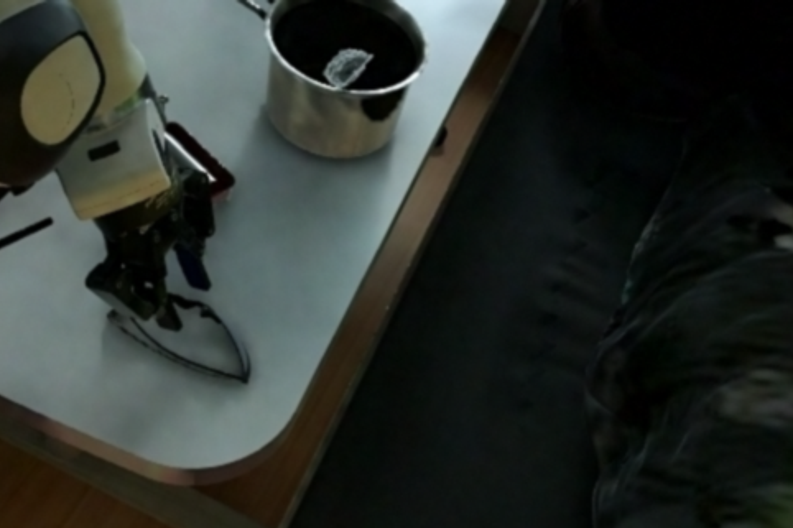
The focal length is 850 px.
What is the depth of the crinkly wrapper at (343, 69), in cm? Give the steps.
Actual span ~ 4.1 cm
Edges: (331, 83), (360, 51)
Apparent span = sqrt((360 - 331)**2 + (83 - 51)**2) = 43 px
Depth = focal length * actual span / apparent span = 850 * 4.1 / 43 = 81.0 cm
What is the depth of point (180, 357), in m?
0.739
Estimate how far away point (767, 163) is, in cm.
112.5
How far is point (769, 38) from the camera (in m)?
1.148
